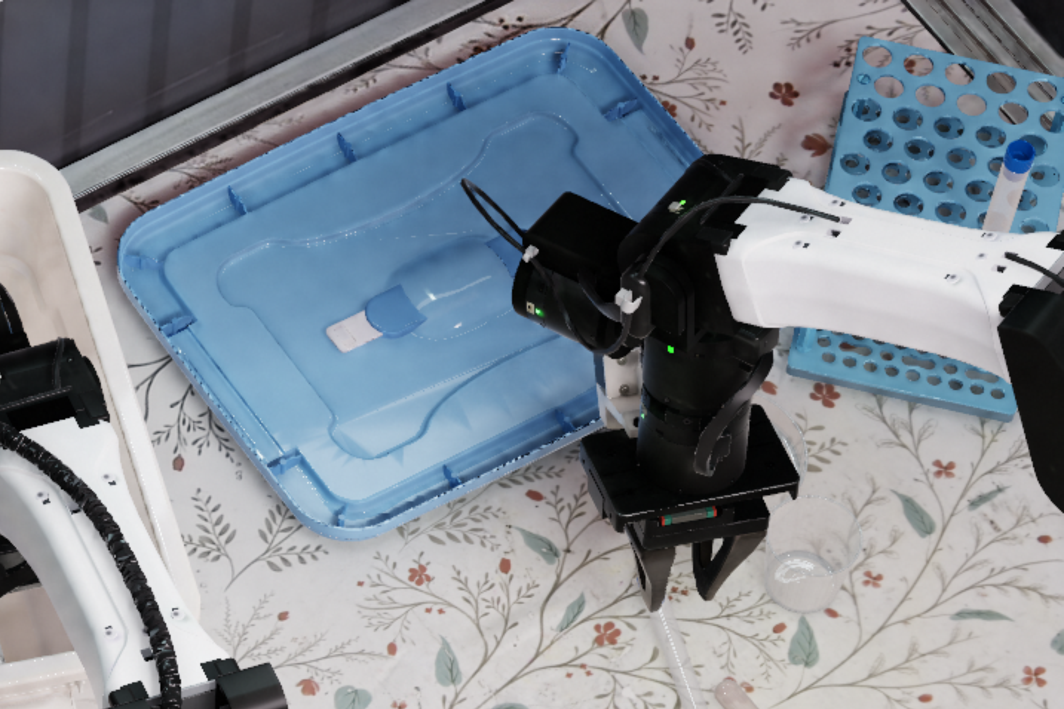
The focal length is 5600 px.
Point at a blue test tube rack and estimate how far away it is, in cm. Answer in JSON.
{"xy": [886, 159], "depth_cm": 313.5}
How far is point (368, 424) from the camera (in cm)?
308.7
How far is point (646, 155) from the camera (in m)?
3.19
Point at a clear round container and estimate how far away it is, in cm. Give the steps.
Location: (815, 574)
Edges: (809, 612), (817, 495)
Size in pixels = sqrt((817 - 809)^2 + (612 - 495)^2) = 117 px
Actual size ≈ 6.3 cm
Distance = focal length * actual size / size in pixels = 5600 * 6.3 / 117 = 301.5 cm
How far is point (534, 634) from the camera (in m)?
3.03
